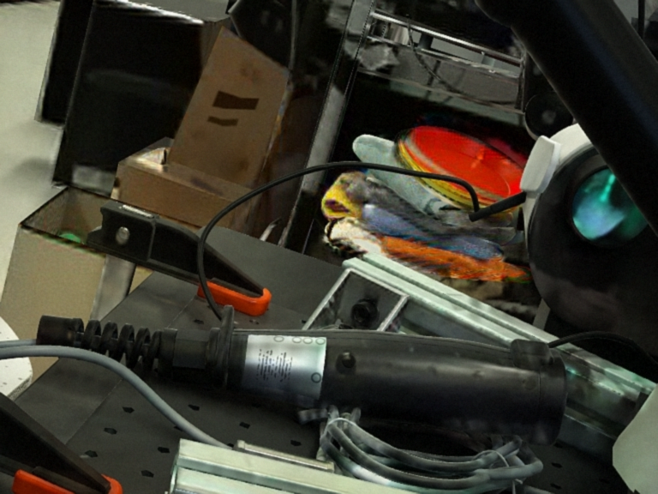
(1) Next: the point at <467, 352> or the plate located at <427, 186>, which is closer to the camera?
[a] the plate located at <427, 186>
[b] the point at <467, 352>
Solution: [b]
(2) How much distance separates the camera from the point at <603, 459>?
[a] 129.9 cm
[b] 75.1 cm
Solution: [b]
(3) What's farther from the viewpoint: the point at <244, 265> or the black cylinder located at <409, 382>?
[a] the point at <244, 265>
[b] the black cylinder located at <409, 382>
Solution: [a]
(4) How far does the point at <451, 473> lie from the point of view of this shot?
[a] 62.6 cm
[b] 28.8 cm
Solution: [a]
